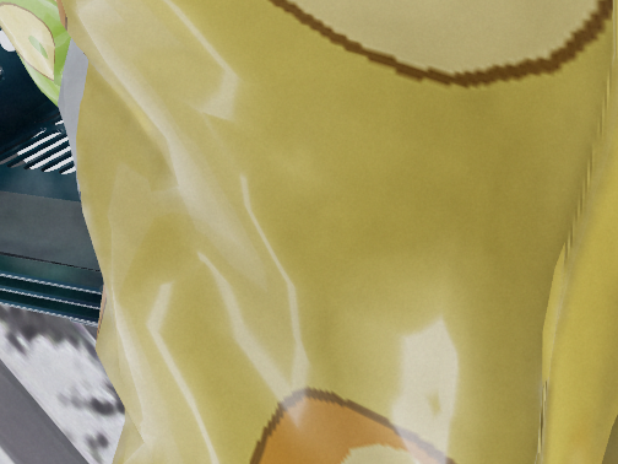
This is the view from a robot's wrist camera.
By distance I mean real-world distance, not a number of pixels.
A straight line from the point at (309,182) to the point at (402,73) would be 11 millimeters long.
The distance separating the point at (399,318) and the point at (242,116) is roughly 16 millimeters.
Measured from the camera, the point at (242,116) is 83 millimeters away.
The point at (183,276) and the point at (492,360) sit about 29 millimeters from each other.
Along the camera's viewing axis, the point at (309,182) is 80 millimeters out.
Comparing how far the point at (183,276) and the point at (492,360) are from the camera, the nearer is the point at (492,360).
